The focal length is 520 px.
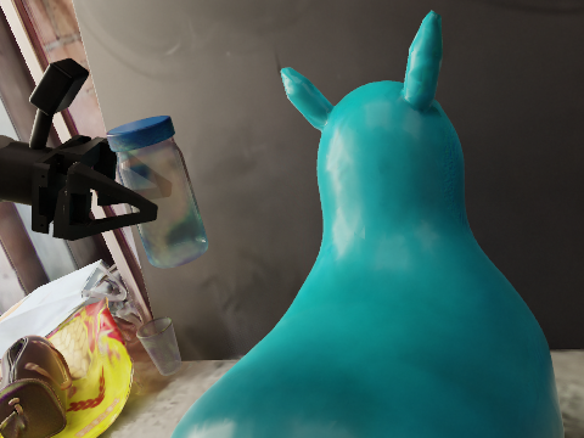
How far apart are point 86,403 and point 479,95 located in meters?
0.823

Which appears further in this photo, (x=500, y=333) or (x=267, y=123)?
(x=267, y=123)

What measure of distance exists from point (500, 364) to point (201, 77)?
64.2cm

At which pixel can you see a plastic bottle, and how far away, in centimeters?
[159, 243], 47.1 centimeters

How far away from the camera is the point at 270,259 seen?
0.862 metres

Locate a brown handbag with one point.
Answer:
[28,386]

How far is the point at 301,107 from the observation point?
0.545 metres

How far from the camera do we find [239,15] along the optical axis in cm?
79.5

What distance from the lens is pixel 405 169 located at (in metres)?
0.476

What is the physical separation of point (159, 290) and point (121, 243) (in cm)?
18.3

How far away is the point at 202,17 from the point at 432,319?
0.624m

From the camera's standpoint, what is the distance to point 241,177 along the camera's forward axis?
850 mm

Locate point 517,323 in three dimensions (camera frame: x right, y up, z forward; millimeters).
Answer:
(182, -84, 429)

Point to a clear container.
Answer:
(162,343)

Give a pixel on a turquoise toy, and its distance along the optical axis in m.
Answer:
[479, 361], 0.369 m

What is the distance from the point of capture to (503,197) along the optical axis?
0.713 m

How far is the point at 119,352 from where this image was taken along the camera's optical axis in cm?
87.6

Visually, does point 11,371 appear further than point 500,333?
Yes

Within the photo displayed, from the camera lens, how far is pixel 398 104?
0.490 metres

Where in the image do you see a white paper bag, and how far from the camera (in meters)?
(50, 307), 1.090 meters

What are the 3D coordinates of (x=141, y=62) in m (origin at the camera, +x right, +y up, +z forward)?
(-0.255, 0.265, 0.875)

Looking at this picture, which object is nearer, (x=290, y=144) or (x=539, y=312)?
(x=539, y=312)
